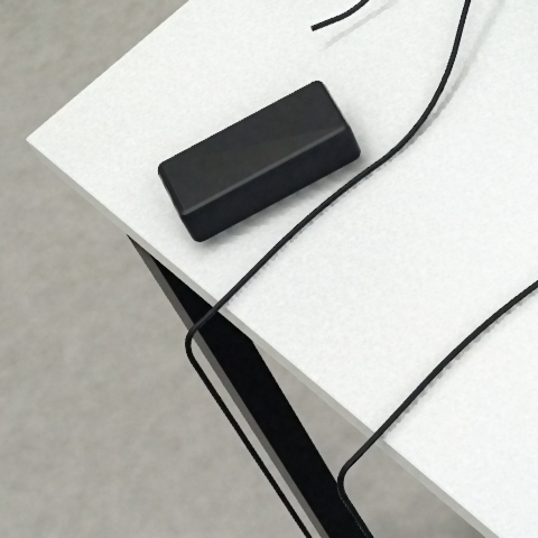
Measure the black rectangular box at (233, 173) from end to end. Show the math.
True span ≈ 12.9 cm
Edge pixels: (173, 206), (343, 115)
Apparent span = sqrt((343 - 173)^2 + (206 - 115)^2) = 193 px
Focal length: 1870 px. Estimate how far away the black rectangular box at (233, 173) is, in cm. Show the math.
Depth = focal length * true span / apparent span = 1870 * 12.9 / 193 = 125.0 cm
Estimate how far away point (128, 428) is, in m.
2.031
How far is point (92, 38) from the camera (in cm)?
241.9
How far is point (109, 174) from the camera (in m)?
1.333
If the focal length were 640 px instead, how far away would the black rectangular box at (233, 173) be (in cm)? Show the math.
Depth = focal length * true span / apparent span = 640 * 12.9 / 193 = 42.8 cm
